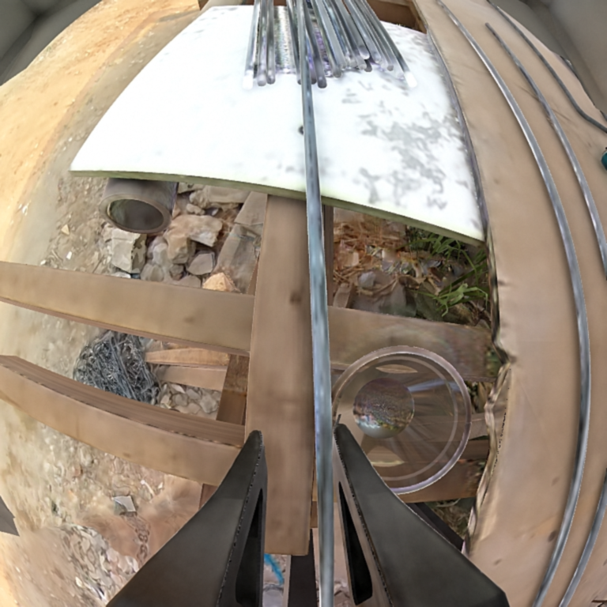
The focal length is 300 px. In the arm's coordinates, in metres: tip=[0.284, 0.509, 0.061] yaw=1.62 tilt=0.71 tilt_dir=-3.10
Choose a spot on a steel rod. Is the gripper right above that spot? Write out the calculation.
Steel rod: at (571, 265)
Going straight down, the gripper lands at: (299, 423)
Error right in the picture ~ 0.173 m
Error up in the picture ~ 0.071 m
Picture right, in the arm's axes = (cos(yaw), sin(yaw)) = (cos(1.62), sin(1.62)) = (-0.049, 0.999)
Picture up, in the arm's axes = (-sin(yaw), cos(yaw)) = (-0.999, -0.049)
Move = error right * picture right + error up * picture up = 0.173 * (-0.049, 0.999) + 0.071 * (-0.999, -0.049) = (-0.079, 0.169) m
New position = tip + move = (0.284, 0.509) + (-0.079, 0.169) = (0.205, 0.678) m
Distance to move = sqrt((-0.079)**2 + 0.169**2) = 0.187 m
Lined up (within 0.02 m)? 0.187 >= 0.02, so no
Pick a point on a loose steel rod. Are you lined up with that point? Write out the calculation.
Loose steel rod: at (318, 250)
Going straight down, the gripper lands at: (299, 423)
Error right in the picture ~ 0.011 m
Error up in the picture ~ 0.076 m
Picture right, in the arm's axes = (cos(yaw), sin(yaw)) = (cos(1.62), sin(1.62)) = (-0.049, 0.999)
Picture up, in the arm's axes = (-sin(yaw), cos(yaw)) = (-0.999, -0.049)
Move = error right * picture right + error up * picture up = 0.011 * (-0.049, 0.999) + 0.076 * (-0.999, -0.049) = (-0.076, 0.007) m
New position = tip + move = (0.284, 0.509) + (-0.076, 0.007) = (0.208, 0.516) m
Distance to move = sqrt((-0.076)**2 + 0.007**2) = 0.076 m
Lined up (within 0.02 m)? 0.076 >= 0.02, so no
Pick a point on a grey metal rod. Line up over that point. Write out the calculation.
Grey metal rod: at (573, 103)
Going straight down, the gripper lands at: (299, 423)
Error right in the picture ~ 0.330 m
Error up in the picture ~ 0.283 m
Picture right, in the arm's axes = (cos(yaw), sin(yaw)) = (cos(1.62), sin(1.62)) = (-0.049, 0.999)
Picture up, in the arm's axes = (-sin(yaw), cos(yaw)) = (-0.999, -0.049)
Move = error right * picture right + error up * picture up = 0.330 * (-0.049, 0.999) + 0.283 * (-0.999, -0.049) = (-0.299, 0.316) m
New position = tip + move = (0.284, 0.509) + (-0.299, 0.316) = (-0.015, 0.825) m
Distance to move = sqrt((-0.299)**2 + 0.316**2) = 0.435 m
Lined up already (within 0.02 m)? 0.435 >= 0.02, so no
